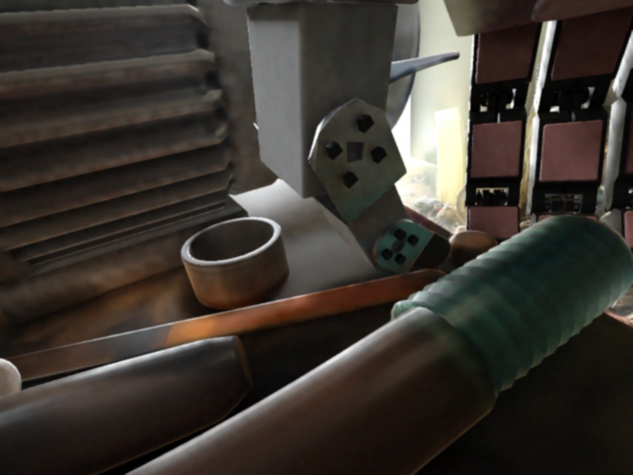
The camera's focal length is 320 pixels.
lens-to-metal sleeve at (253,248) distance	18.0 centimeters
range to the surface at (471,87)	17.4 centimeters
measured depth of the surface at (14,296)	15.1 centimeters
distance the surface at (180,160) to the surface at (471,87)	15.7 centimeters
